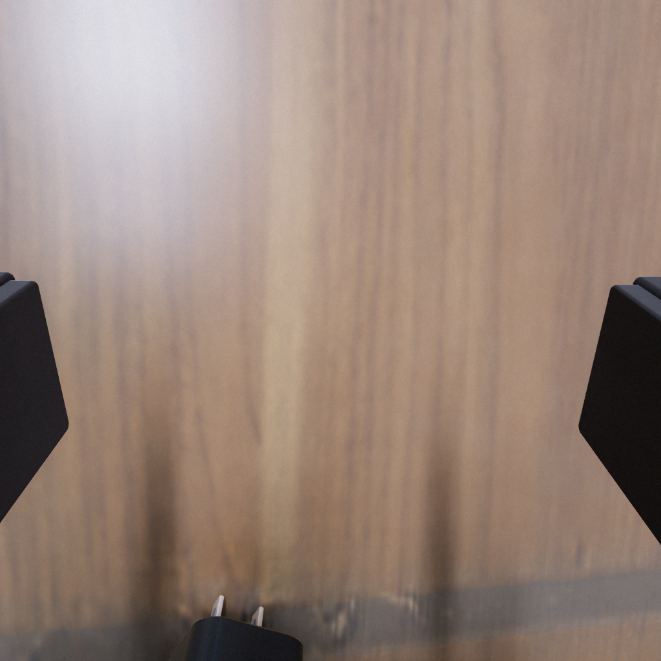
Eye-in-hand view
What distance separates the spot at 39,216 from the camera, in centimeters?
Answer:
14.6 cm
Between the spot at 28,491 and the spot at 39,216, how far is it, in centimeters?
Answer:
7.5 cm
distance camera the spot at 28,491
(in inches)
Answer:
6.0 in
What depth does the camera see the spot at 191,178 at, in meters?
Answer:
0.153 m
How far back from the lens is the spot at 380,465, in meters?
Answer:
0.174 m
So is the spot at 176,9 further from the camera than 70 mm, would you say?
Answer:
yes
